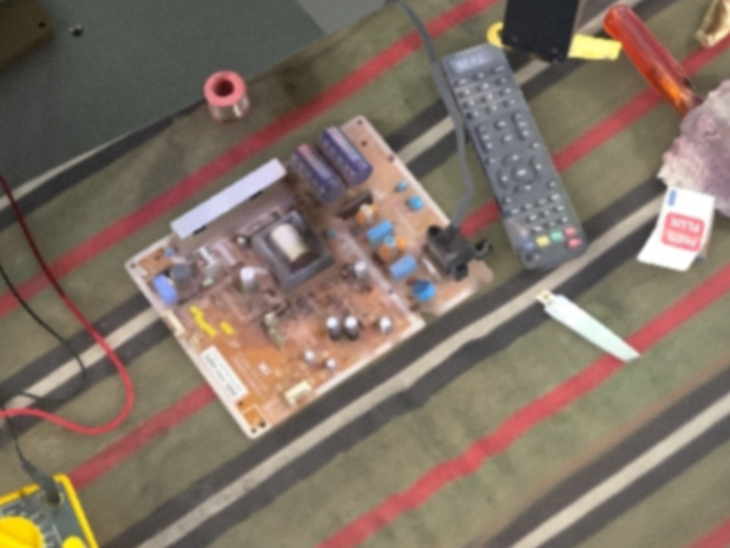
Q1. What is the width of the circuit board at (354, 240), in metres?
A1. 0.20

Q2. how far between the red-orange tool handle at (658, 77) and the grey remote control at (498, 101)
Answer in metres.
A2. 0.11

